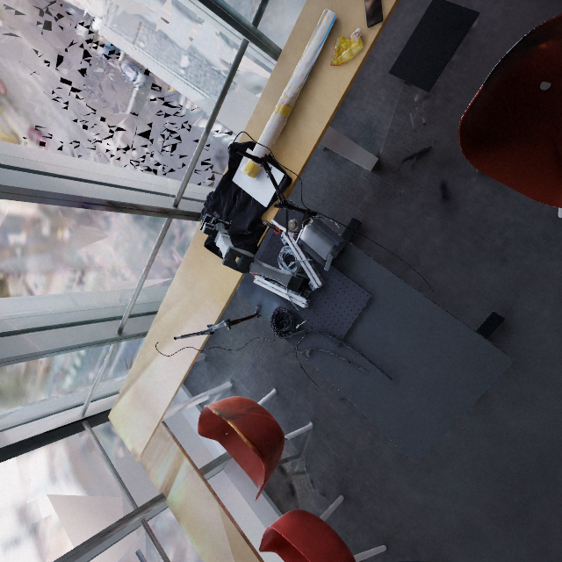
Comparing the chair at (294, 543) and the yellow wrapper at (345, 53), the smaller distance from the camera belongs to the yellow wrapper.
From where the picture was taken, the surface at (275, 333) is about 1.94 meters away.
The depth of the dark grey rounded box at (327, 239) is 1.68 meters.
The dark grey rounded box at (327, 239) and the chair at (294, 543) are 1.64 meters apart.
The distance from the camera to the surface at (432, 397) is 1.54 meters.
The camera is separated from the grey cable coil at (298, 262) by 1.83 meters.
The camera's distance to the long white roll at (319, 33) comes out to 1.75 meters.
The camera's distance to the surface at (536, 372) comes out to 2.00 meters.
